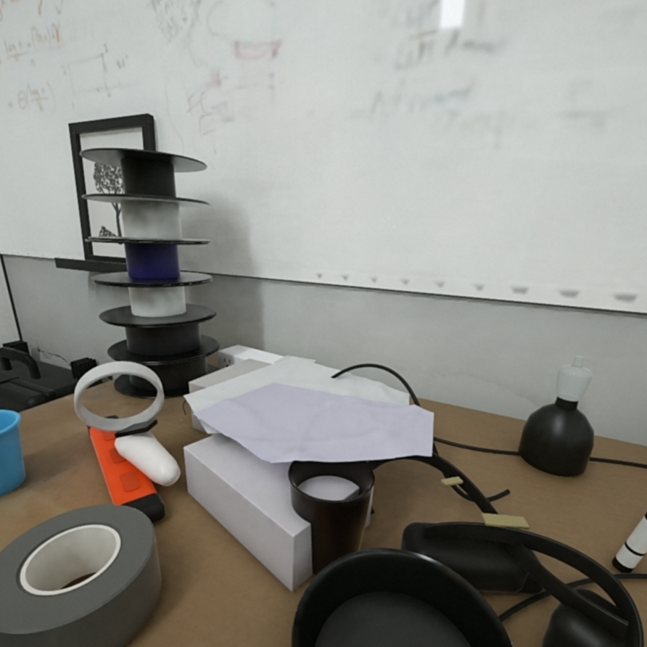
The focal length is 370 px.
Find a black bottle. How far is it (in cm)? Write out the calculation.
Position in the image: (566, 437)
Edge pixels: (546, 472), (583, 357)
Size in pixels = sqrt((583 - 546)^2 + (472 - 357)^2) = 121 px
Real size: about 15.2 cm
Depth = focal length * real size / size in pixels = 370 * 15.2 / 121 = 46.5 cm
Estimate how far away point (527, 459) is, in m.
0.489
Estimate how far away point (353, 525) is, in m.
0.299
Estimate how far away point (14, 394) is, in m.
0.950
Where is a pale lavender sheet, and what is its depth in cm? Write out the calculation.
Position in the image: (265, 429)
Edge pixels: (206, 422), (433, 422)
Size in pixels = 433 - 206 = 227 px
Real size: about 24.9 cm
Depth = focal length * real size / size in pixels = 370 * 24.9 / 227 = 40.6 cm
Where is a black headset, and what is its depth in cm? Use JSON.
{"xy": [598, 645], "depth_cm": 22.5}
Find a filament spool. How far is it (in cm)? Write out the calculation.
Position in the image: (150, 306)
Edge pixels: (153, 285), (154, 325)
Size in pixels = sqrt((154 - 153)^2 + (325 - 285)^2) = 40 px
Real size: about 6.6 cm
Depth = focal length * real size / size in pixels = 370 * 6.6 / 40 = 61.0 cm
